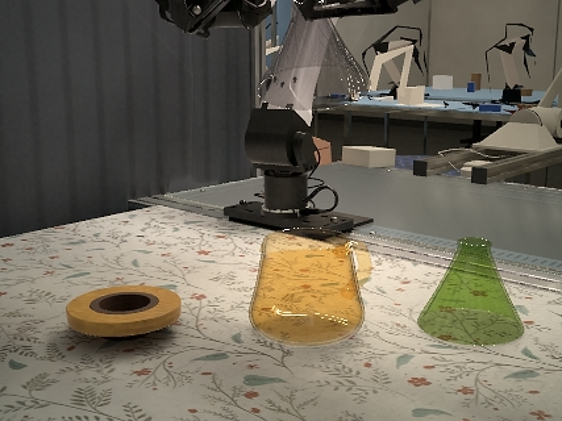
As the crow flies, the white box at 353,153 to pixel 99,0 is 62.8 cm.
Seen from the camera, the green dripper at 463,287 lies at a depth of 65.5 cm.
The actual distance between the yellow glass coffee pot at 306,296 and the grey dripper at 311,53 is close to 21.9 cm.
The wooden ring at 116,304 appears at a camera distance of 69.4 cm.
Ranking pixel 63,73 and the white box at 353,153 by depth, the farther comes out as the white box at 353,153.
